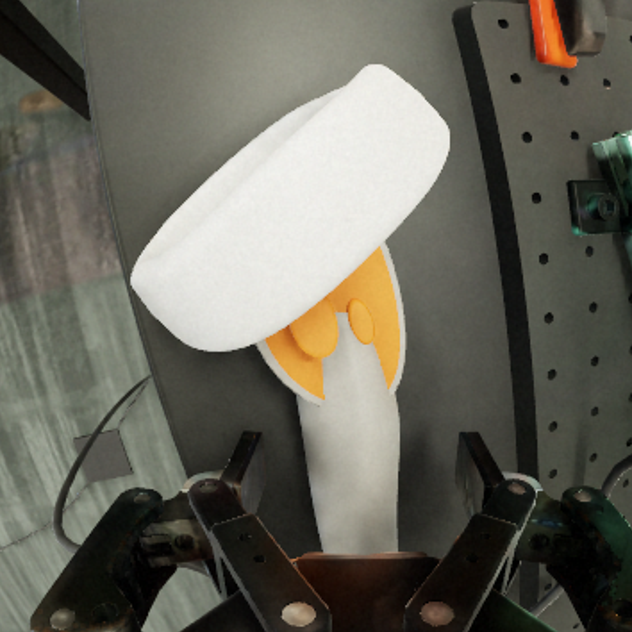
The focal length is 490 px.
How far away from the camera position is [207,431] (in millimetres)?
187

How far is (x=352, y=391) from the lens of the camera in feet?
0.491

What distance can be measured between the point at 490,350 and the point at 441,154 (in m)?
0.117

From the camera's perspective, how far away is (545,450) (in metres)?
0.199

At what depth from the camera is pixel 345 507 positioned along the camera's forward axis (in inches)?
6.26

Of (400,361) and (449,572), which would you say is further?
(400,361)

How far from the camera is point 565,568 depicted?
0.369ft

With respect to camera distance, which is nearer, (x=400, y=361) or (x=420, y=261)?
(x=400, y=361)

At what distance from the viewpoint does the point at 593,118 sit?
0.178 meters

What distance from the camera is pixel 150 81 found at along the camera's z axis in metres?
0.162

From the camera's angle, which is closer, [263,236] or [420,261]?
[263,236]

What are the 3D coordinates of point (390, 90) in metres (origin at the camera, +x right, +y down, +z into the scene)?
(0.016, -0.052, 0.102)

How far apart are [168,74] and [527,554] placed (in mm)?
201

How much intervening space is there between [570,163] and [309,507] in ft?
0.613

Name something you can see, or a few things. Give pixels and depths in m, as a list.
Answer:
- controller (265, 238): 0.093 m

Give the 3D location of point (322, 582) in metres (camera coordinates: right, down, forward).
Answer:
(0.001, 0.056, 0.092)

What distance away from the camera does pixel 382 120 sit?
0.097 m

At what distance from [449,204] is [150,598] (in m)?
0.174
